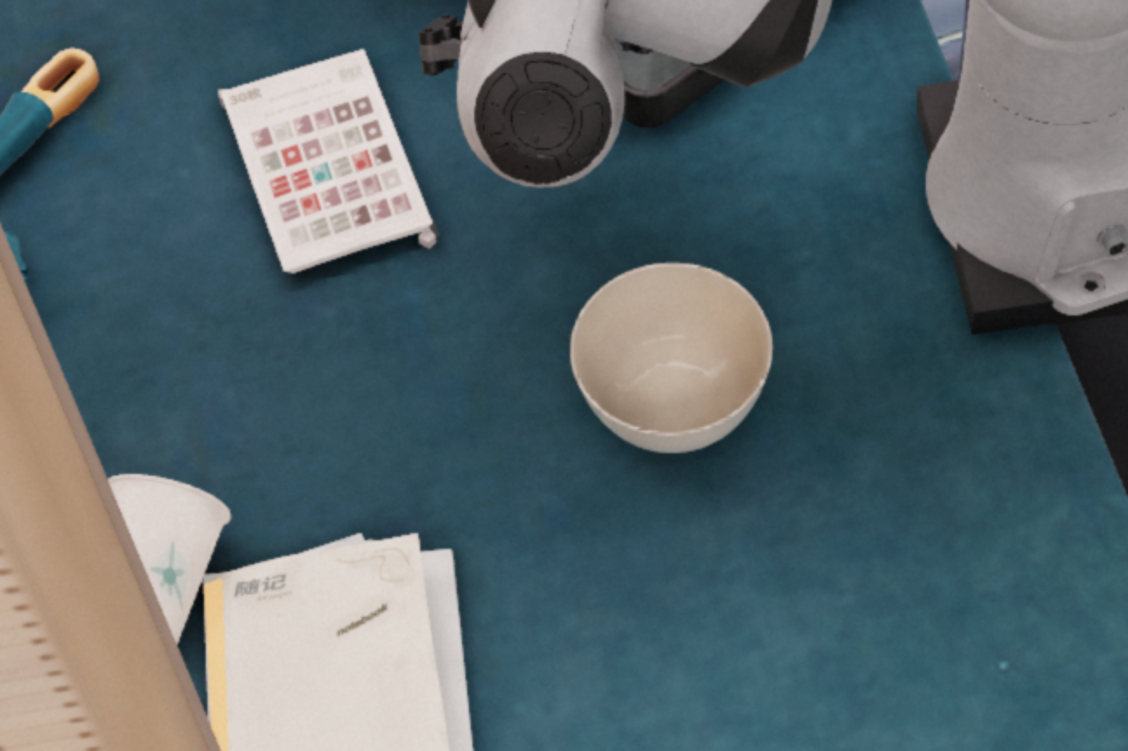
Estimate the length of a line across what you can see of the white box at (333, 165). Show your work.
Physical size ≈ 9.5 cm
Endpoints: (256, 194), (399, 141)
Size in pixels = √((399 − 256)² + (194 − 141)²) = 153 px
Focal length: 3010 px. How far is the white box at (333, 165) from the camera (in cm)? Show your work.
Depth = focal length × physical size / size in pixels = 3010 × 9.5 / 153 = 186.9 cm
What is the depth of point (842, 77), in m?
1.917
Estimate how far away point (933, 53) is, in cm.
192.3
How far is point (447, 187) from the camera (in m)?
1.887
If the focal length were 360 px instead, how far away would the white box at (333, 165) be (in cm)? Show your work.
Depth = focal length × physical size / size in pixels = 360 × 9.5 / 153 = 22.4 cm
